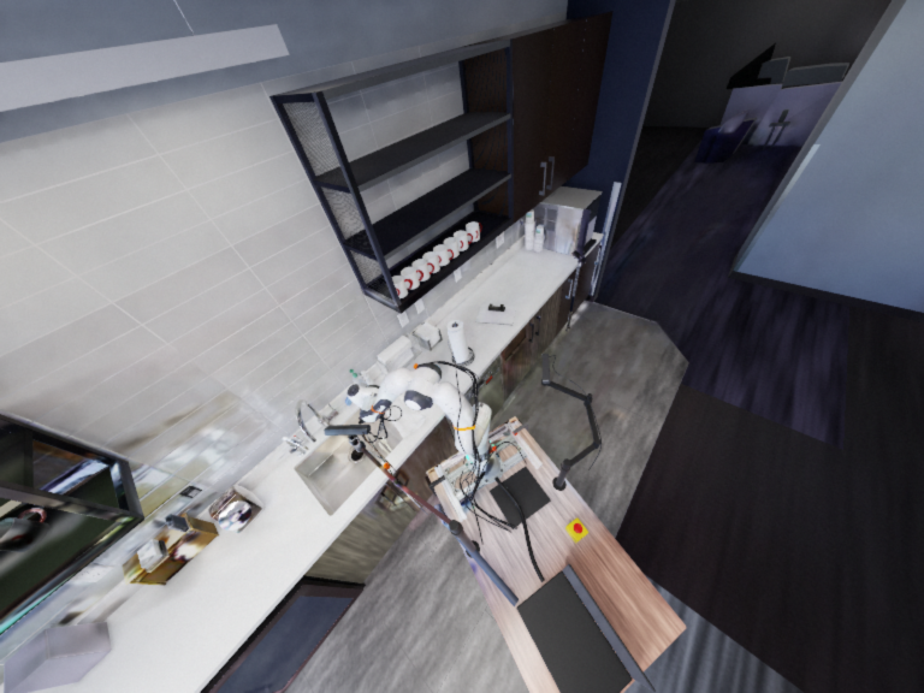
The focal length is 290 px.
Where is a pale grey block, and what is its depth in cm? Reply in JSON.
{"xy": [47, 651], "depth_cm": 108.2}
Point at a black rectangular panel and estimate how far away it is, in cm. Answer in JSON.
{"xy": [566, 643], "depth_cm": 108.3}
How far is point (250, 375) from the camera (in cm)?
138.9
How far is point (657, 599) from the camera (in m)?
1.140
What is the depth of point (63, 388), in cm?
94.4
